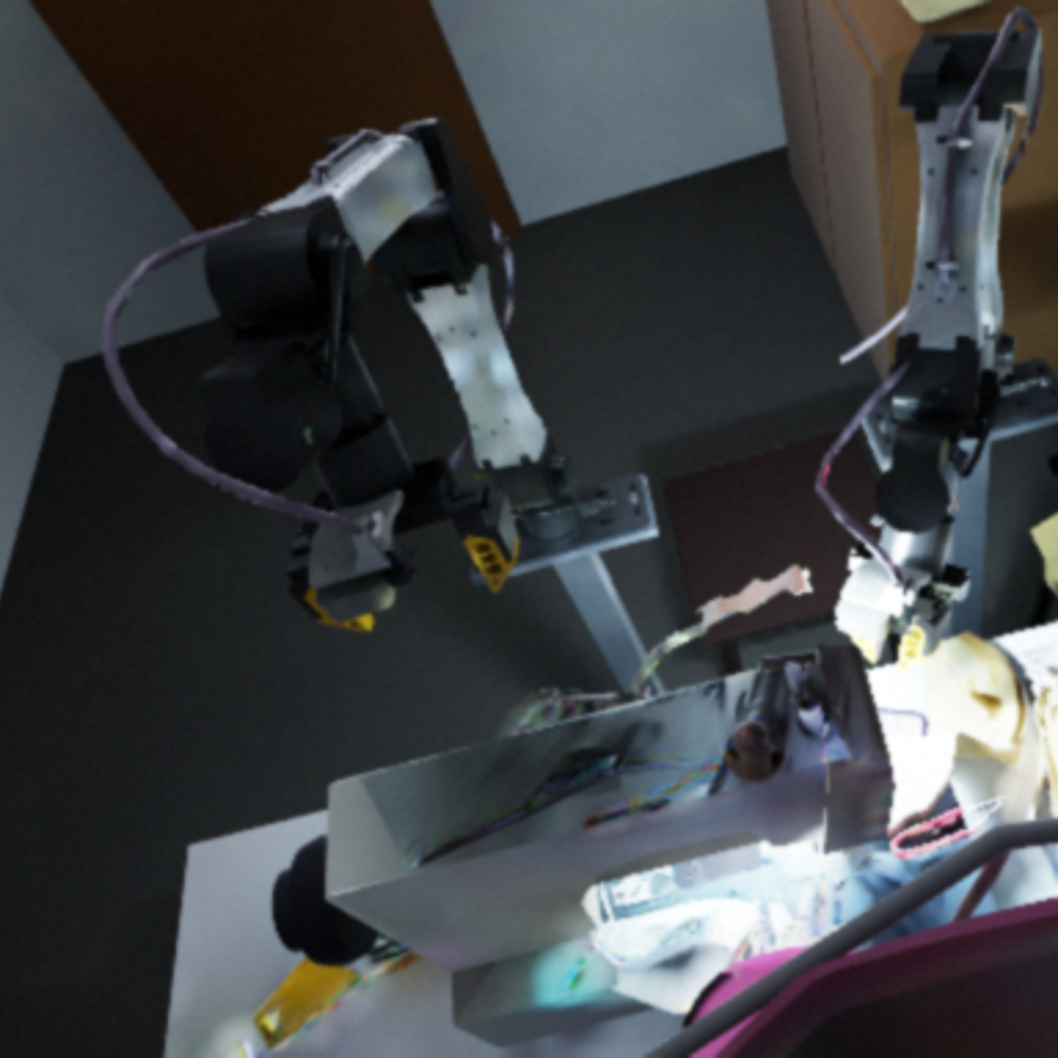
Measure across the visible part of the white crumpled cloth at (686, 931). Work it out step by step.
True size ≈ 12.9 cm
Endpoints: (601, 951), (760, 915)
Size in the image = sqrt((760 - 601)^2 + (951 - 915)^2) = 163 px
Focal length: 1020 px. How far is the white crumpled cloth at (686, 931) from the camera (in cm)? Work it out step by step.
Depth = focal length * true size / size in the image = 1020 * 12.9 / 163 = 80.7 cm
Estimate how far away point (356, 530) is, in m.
0.601
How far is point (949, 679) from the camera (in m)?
1.007
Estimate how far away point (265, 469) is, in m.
0.581
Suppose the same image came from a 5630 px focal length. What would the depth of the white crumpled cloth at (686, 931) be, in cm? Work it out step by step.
Depth = focal length * true size / size in the image = 5630 * 12.9 / 163 = 445.6 cm
